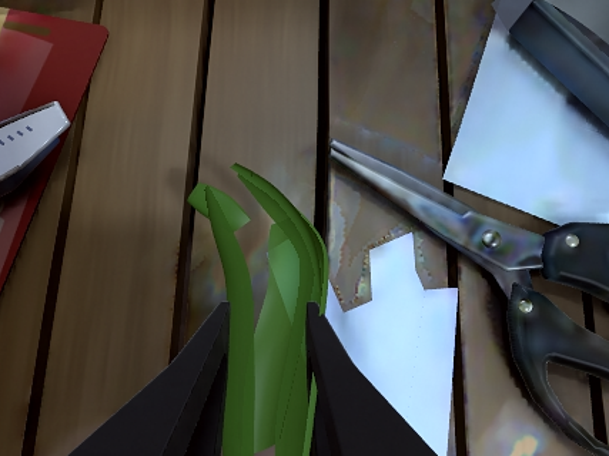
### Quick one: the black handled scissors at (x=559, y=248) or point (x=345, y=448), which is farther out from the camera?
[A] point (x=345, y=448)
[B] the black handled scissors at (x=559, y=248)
[B]

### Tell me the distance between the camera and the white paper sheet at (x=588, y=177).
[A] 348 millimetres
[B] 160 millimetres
[B]

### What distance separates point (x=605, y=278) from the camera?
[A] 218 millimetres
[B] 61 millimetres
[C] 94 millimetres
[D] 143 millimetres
[D]

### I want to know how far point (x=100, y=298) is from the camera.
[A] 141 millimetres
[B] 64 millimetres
[A]

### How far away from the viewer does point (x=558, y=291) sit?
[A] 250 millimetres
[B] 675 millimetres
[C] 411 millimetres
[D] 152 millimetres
[D]

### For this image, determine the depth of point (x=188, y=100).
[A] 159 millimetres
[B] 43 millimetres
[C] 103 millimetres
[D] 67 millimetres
[A]

